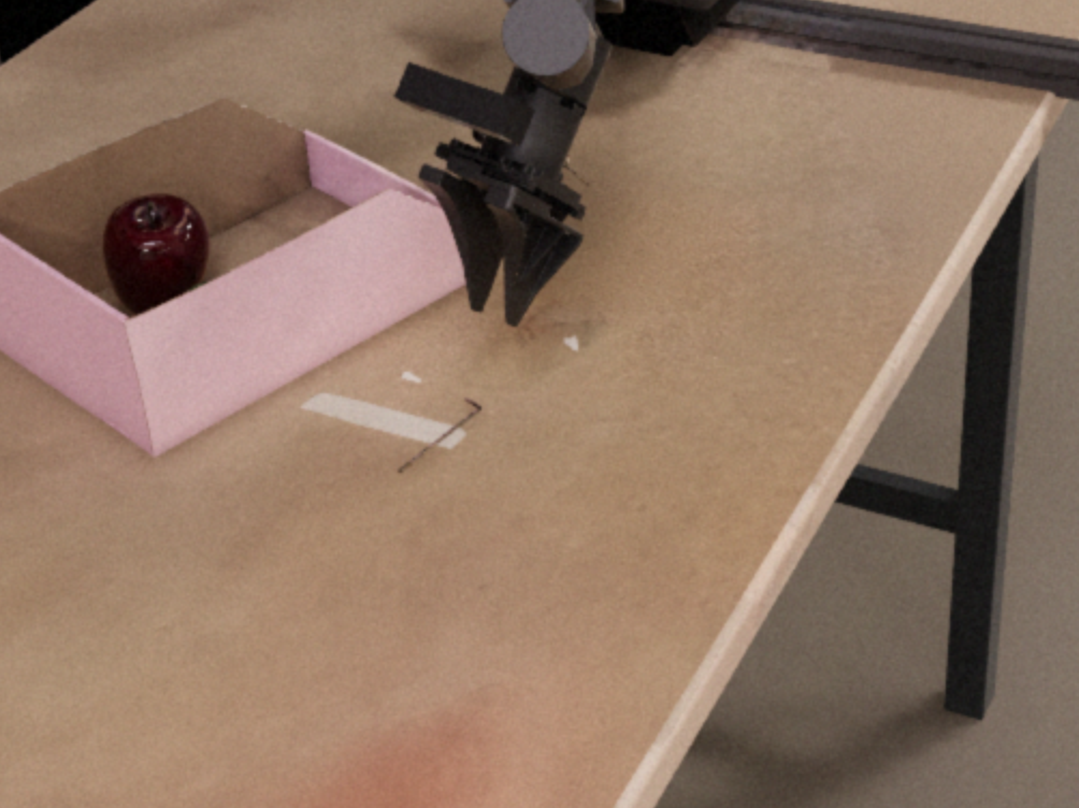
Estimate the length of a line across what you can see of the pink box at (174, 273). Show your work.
Physical size ≈ 32.3 cm
Opposite edges: (10, 356), (384, 169)
Size in pixels = √((384 − 10)² + (356 − 169)²) = 418 px
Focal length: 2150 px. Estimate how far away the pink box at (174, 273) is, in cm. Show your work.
Depth = focal length × physical size / size in pixels = 2150 × 32.3 / 418 = 166.1 cm
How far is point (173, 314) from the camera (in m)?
1.45
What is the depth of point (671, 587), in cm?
138.3
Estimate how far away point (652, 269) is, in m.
1.69
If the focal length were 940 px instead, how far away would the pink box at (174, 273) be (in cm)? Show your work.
Depth = focal length × physical size / size in pixels = 940 × 32.3 / 418 = 72.6 cm
